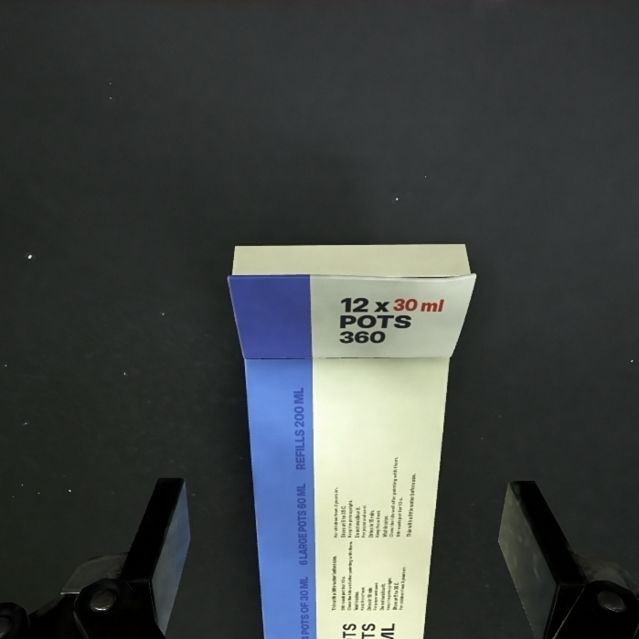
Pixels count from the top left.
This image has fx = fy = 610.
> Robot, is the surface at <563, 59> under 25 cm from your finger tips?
Yep.
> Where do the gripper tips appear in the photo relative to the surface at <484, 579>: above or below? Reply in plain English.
In the photo, the gripper tips are above the surface at <484, 579>.
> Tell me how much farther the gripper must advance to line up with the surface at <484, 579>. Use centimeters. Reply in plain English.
The gripper's remaining advance to be level with the surface at <484, 579> is 8.8 cm.
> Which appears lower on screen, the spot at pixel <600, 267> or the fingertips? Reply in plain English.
The fingertips are lower in the 2D image.
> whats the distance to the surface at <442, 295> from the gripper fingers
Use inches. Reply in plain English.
The distance separating the surface at <442, 295> from the fingertips is 2.4 in.
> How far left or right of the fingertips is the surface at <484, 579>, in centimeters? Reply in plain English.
With respect to the gripper tips, the lateral displacement of the surface at <484, 579> is 7.8 cm right.
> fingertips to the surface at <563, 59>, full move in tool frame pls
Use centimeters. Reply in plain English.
The hand-frame displacement from the fingertips to the surface at <563, 59> is 7.6 cm right, 11.0 cm up and 8.6 cm forward.
